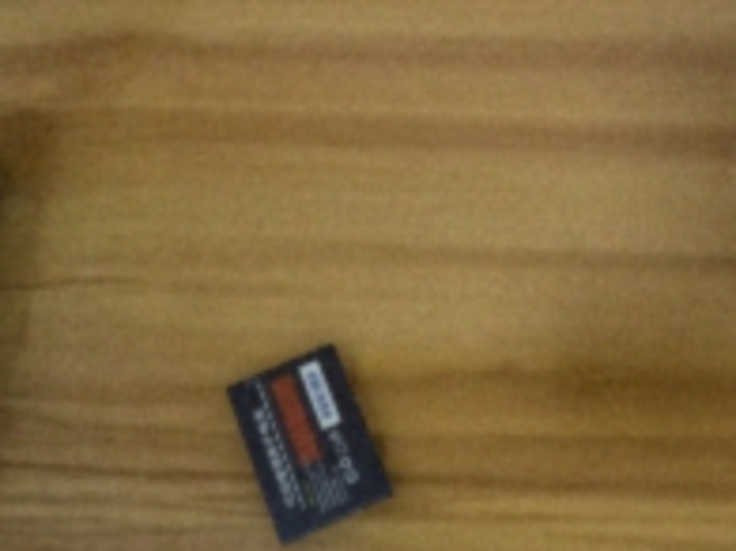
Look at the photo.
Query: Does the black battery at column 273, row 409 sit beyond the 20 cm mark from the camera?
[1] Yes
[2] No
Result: [1]
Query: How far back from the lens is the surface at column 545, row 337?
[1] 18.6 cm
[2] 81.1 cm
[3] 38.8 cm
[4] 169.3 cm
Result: [3]
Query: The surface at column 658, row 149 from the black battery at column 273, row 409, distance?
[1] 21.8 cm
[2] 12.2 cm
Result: [1]
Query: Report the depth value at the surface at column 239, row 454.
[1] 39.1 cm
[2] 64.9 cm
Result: [1]
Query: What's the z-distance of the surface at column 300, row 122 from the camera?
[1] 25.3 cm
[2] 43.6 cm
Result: [2]
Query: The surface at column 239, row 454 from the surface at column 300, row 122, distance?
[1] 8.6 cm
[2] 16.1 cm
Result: [2]
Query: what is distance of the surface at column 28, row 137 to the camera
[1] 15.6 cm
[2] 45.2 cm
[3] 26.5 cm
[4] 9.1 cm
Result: [2]
